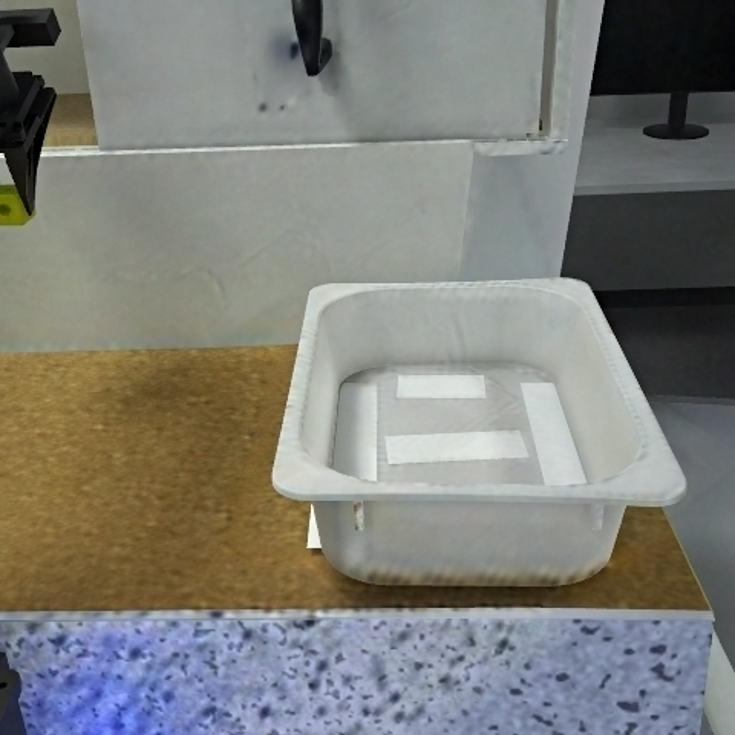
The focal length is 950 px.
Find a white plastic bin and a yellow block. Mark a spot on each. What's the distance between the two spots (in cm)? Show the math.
White plastic bin: at (513, 486), depth ~ 67.4 cm
Yellow block: at (2, 201), depth ~ 92.2 cm
Gap in the image plane ~ 50.3 cm
Depth gap = 92.2 - 67.4 = 24.8 cm
Distance = sqrt(gap in the image plane**2 + depth gap**2) = sqrt(50.3**2 + 24.8**2) = 56.1 cm
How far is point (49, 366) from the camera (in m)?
1.14
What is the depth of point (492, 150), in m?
1.03
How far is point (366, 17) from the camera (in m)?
0.99
